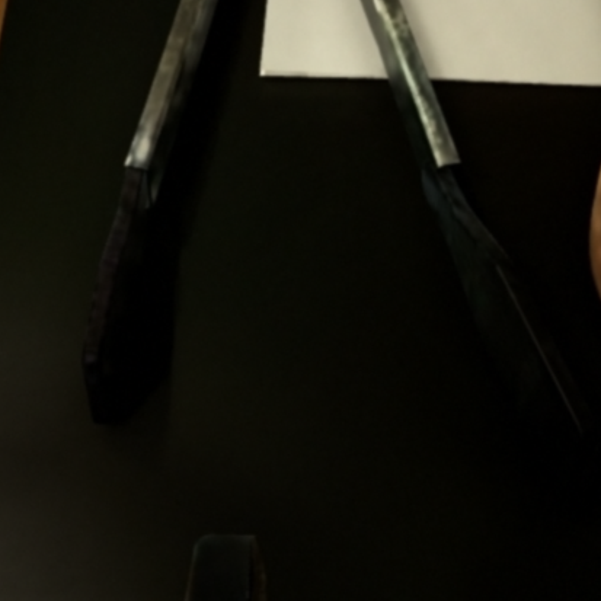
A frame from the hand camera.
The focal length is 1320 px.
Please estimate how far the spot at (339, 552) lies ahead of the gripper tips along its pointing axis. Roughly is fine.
About 0.14 m.
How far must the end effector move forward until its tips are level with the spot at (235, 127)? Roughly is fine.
About 0.25 m.
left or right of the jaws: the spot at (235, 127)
Left.
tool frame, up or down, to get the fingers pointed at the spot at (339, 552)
Down.
